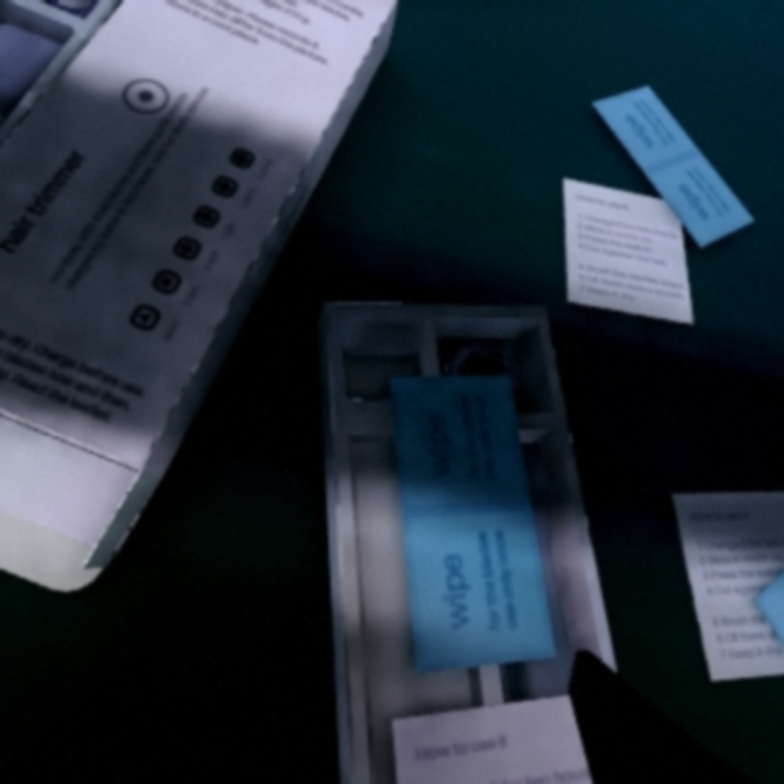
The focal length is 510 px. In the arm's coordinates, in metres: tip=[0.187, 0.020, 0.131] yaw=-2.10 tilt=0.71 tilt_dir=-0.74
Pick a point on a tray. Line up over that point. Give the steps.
Tray: pixel (360, 607)
Where the gripper would land: (329, 626)
Error right in the image ≈ 0.008 m
Error up in the image ≈ 0.008 m
Image right, in the arm's axes = (cos(yaw), sin(yaw)) = (cos(-2.10), sin(-2.10)) = (-0.505, -0.863)
Image up, in the arm's axes = (-sin(yaw), cos(yaw)) = (0.863, -0.505)
Move = error right × image right + error up × image up = 0.008 × (-0.505, -0.863) + 0.008 × (0.863, -0.505) = (0.003, -0.011) m
New position = tip + move = (0.187, 0.020) + (0.003, -0.011) = (0.190, 0.009) m
Length of the move = √(0.003² + (-0.011)²) = 0.011 m
Lined up before moving (within 0.02 m)? 0.011 < 0.02, so yes
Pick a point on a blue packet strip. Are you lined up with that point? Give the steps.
Blue packet strip: pixel (470, 605)
Where the gripper would land: (329, 626)
Error right in the image ≈ 0.046 m
Error up in the image ≈ 0.008 m
Image right, in the arm's axes = (cos(yaw), sin(yaw)) = (cos(-2.10), sin(-2.10)) = (-0.505, -0.863)
Image up, in the arm's axes = (-sin(yaw), cos(yaw)) = (0.863, -0.505)
Move = error right × image right + error up × image up = 0.046 × (-0.505, -0.863) + 0.008 × (0.863, -0.505) = (-0.016, -0.044) m
New position = tip + move = (0.187, 0.020) + (-0.016, -0.044) = (0.171, -0.024) m
Length of the move = √((-0.016)² + (-0.044)²) = 0.047 m
Lined up (within 0.02 m)? 0.047 ≥ 0.02, so no
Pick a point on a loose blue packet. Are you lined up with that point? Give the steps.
Loose blue packet: pixel (656, 158)
Where the gripper would land: (329, 626)
Error right in the image ≈ 0.185 m
Error up in the image ≈ 0.242 m
Image right, in the arm's axes = (cos(yaw), sin(yaw)) = (cos(-2.10), sin(-2.10)) = (-0.505, -0.863)
Image up, in the arm's axes = (-sin(yaw), cos(yaw)) = (0.863, -0.505)
Move = error right × image right + error up × image up = 0.185 × (-0.505, -0.863) + 0.242 × (0.863, -0.505) = (0.115, -0.282) m
New position = tip + move = (0.187, 0.020) + (0.115, -0.282) = (0.302, -0.262) m
Length of the move = √(0.115² + (-0.282)²) = 0.305 m
Lined up (within 0.02 m)? 0.305 ≥ 0.02, so no
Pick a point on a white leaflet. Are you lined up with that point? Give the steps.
White leaflet: pixel (740, 646)
Where the gripper would land: (329, 626)
Error right in the image ≈ 0.175 m
Error up in the image ≈ -0.012 m
Image right, in the arm's axes = (cos(yaw), sin(yaw)) = (cos(-2.10), sin(-2.10)) = (-0.505, -0.863)
Image up, in the arm's axes = (-sin(yaw), cos(yaw)) = (0.863, -0.505)
Move = error right × image right + error up × image up = 0.175 × (-0.505, -0.863) + (-0.012) × (0.863, -0.505) = (-0.099, -0.145) m
New position = tip + move = (0.187, 0.020) + (-0.099, -0.145) = (0.088, -0.125) m
Length of the move = √((-0.099)² + (-0.145)²) = 0.176 m
Lined up (within 0.02 m)? 0.176 ≥ 0.02, so no
